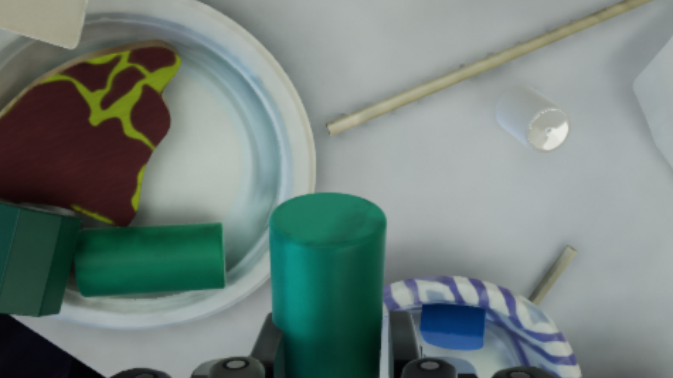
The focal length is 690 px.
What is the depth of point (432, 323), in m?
0.33
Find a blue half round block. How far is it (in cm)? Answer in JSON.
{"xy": [472, 323], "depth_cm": 32.9}
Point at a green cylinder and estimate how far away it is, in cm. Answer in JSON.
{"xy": [322, 367], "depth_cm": 17.5}
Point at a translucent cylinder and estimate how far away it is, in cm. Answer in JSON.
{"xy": [551, 122], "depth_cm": 29.5}
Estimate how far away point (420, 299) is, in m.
0.32
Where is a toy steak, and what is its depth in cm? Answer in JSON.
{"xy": [111, 128], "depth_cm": 27.4}
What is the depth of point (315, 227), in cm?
16.6
